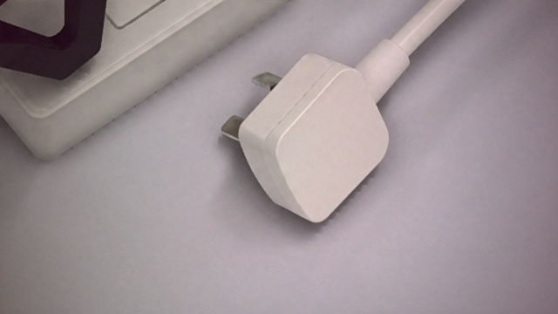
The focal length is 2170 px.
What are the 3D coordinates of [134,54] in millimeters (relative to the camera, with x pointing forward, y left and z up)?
(595, 40, 28)

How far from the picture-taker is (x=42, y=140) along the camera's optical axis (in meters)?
0.597

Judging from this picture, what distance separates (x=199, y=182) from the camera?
0.604 metres

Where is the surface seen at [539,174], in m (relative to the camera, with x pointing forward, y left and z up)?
(0.606, -0.073, -0.005)

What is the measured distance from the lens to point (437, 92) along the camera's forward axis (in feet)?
2.029

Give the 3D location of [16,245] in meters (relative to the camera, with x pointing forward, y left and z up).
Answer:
(0.594, 0.072, -0.024)

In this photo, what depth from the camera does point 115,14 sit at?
1.966 ft

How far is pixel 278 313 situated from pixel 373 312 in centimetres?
2.6

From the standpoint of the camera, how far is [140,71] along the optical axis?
60.2 cm

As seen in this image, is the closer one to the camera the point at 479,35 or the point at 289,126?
the point at 289,126

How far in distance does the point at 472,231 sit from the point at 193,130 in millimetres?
84

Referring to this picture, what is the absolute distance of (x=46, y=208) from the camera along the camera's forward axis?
60.0cm

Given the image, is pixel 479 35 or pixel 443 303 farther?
pixel 479 35

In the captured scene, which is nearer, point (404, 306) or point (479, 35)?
point (404, 306)

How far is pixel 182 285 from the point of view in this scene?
1.934ft

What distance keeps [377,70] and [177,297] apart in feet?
0.270

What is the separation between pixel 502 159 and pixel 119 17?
0.114 metres

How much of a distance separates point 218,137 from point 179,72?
0.023 m

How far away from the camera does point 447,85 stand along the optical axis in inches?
24.40

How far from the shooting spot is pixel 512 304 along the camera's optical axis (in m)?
0.588

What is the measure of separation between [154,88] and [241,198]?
42mm
